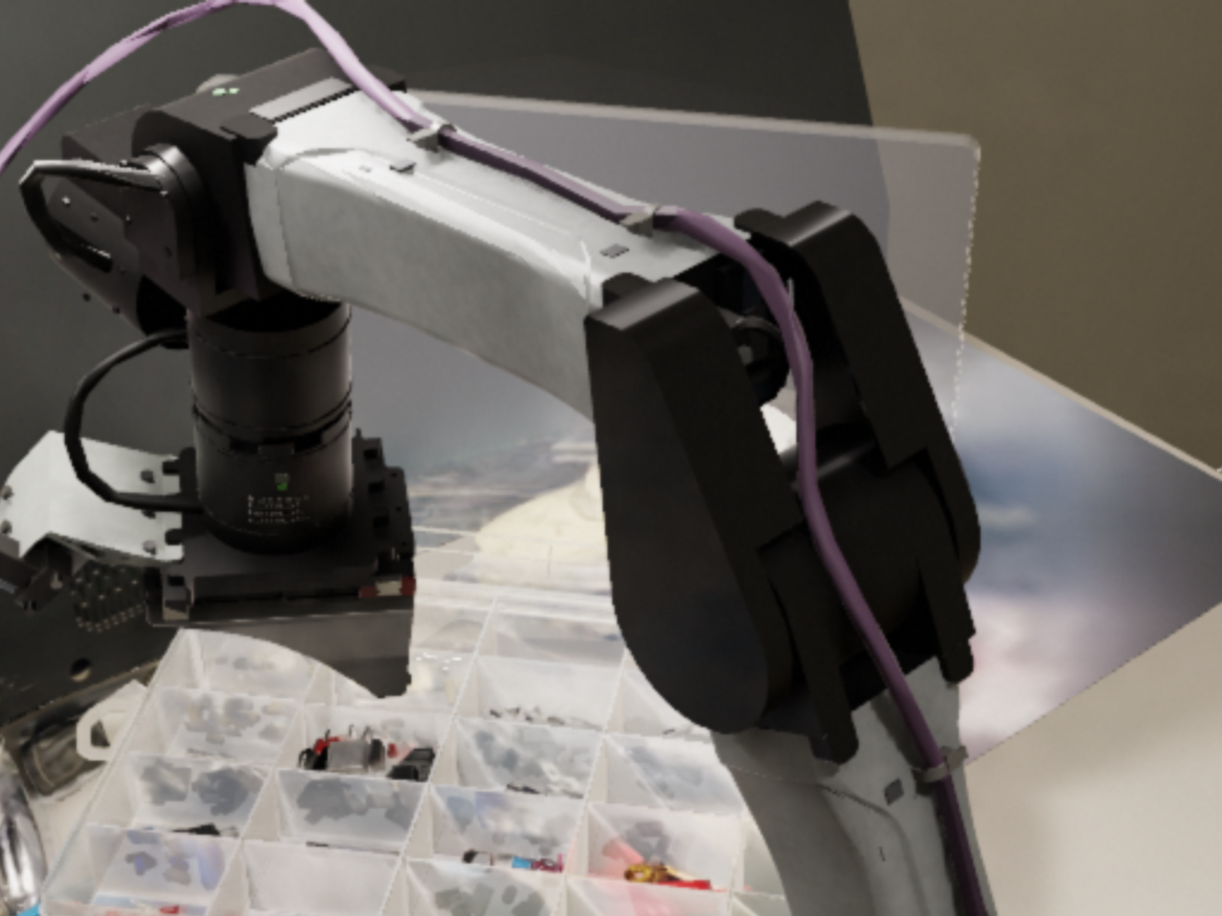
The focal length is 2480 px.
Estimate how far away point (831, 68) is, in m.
1.309
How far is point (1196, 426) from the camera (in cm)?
273.8
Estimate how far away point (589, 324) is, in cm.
66.3
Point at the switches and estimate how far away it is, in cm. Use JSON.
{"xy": [371, 756], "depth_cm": 104.1}
